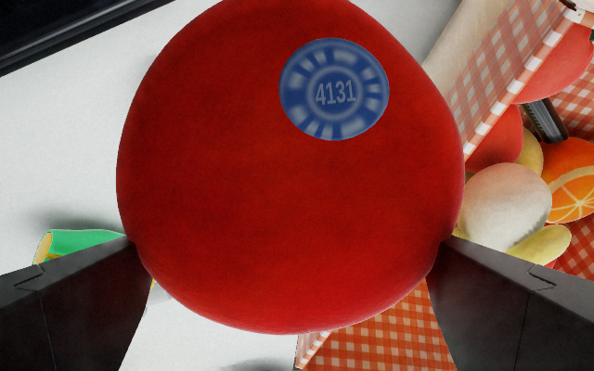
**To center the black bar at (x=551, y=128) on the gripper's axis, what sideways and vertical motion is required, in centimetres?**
Move 14.4 centimeters to the right and 4.4 centimeters down.

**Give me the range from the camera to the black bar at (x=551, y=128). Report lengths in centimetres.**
About 34.8 centimeters.

